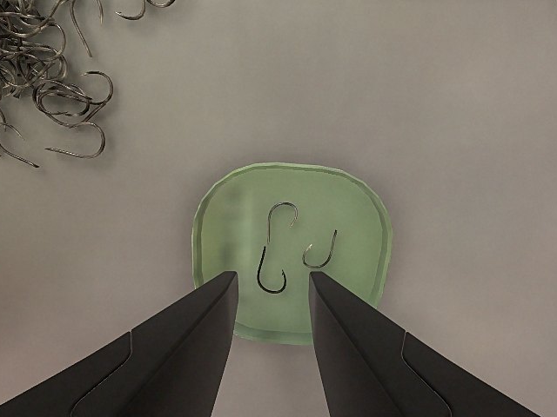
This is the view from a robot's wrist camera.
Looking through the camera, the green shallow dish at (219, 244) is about 0.083 m away.
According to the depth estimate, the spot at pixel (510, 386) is 0.098 m from the camera.
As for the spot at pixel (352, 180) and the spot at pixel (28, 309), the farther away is the spot at pixel (28, 309).
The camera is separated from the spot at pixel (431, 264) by 0.085 m.
